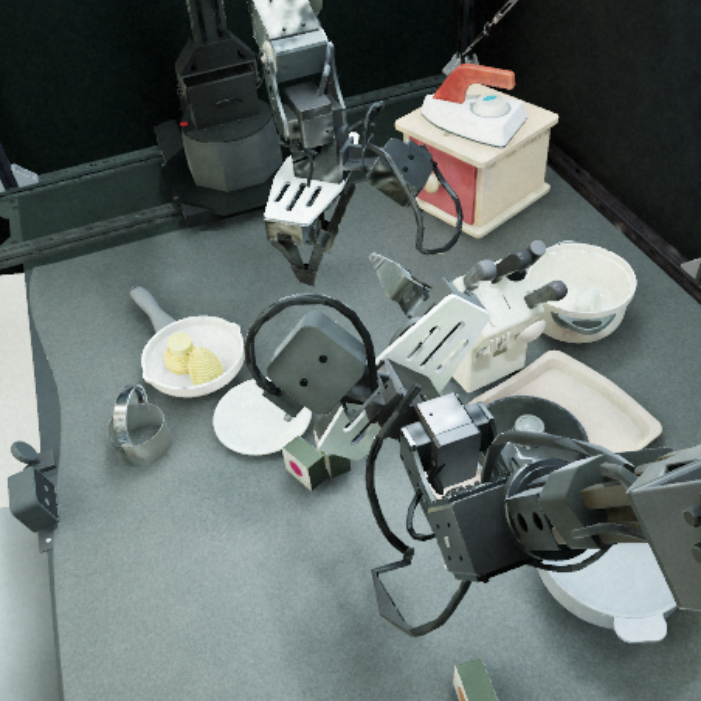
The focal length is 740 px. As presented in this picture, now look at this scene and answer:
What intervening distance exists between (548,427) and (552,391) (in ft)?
0.214

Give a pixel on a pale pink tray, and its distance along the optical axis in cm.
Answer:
(580, 393), 76.1 cm

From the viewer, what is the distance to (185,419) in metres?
0.775

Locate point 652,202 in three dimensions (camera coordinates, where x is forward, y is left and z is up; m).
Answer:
(0.911, -0.369, 0.181)

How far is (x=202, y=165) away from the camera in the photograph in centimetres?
99.4

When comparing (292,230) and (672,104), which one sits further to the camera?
(672,104)

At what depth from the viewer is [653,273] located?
2.906ft

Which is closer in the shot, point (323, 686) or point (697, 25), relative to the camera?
point (323, 686)

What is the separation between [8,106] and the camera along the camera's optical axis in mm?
1029

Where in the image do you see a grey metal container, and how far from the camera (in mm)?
(158, 450), 732 mm

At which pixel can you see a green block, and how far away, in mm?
[469,680], 535 mm

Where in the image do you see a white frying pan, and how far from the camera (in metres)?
(205, 332), 0.845 metres

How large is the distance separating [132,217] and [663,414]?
0.714 m

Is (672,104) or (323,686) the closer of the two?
(323,686)

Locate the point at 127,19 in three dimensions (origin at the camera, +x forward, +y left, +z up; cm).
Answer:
(103.6, 31.1, 46.2)

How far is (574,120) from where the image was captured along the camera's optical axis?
101.3cm

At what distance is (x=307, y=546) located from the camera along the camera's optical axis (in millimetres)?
661

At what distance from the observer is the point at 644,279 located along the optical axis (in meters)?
0.879

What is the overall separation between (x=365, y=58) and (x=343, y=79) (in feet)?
0.155

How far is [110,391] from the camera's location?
0.810 meters

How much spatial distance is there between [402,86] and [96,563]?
0.895 metres
